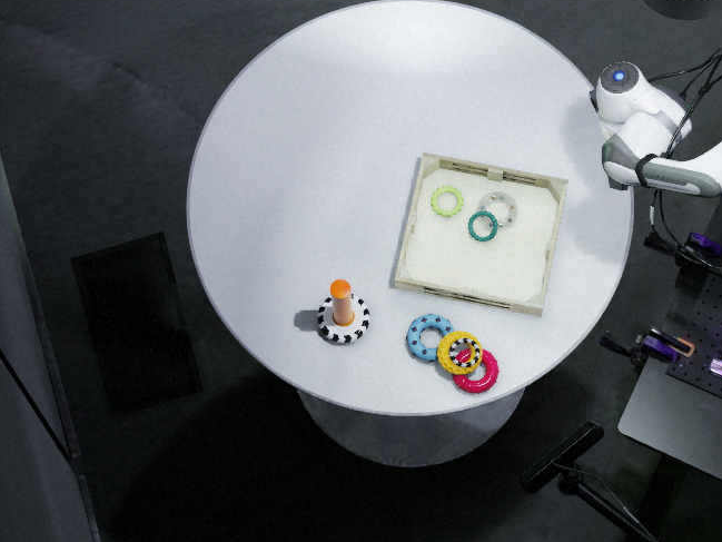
> how far between the orange post at pixel (x=343, y=309) and the red ring at pixel (x=491, y=368)
No need to be exact.
Approximately 1 ft.
> Please tell me the depth of the orange post at pixel (x=343, y=309) as seen from the camera. No need to be exact.
Approximately 14 ft.
> Say the depth of the yellow ring at pixel (x=455, y=335). No need to be exact.
Approximately 14 ft.
> Please give distance of the point at (x=295, y=521) from the yellow ring at pixel (x=455, y=335). No need to be exact.
Approximately 4 ft.
> The blue ring at pixel (x=427, y=354) is how far from the camera? No need to be exact.
Approximately 14 ft.
> What's the depth of the point at (x=195, y=101) in this frame? No need to be exact.
Approximately 19 ft.
> Measure the wooden tray at pixel (x=503, y=267) to the point at (x=195, y=101), straight line. No need to be exact.
Approximately 5 ft.
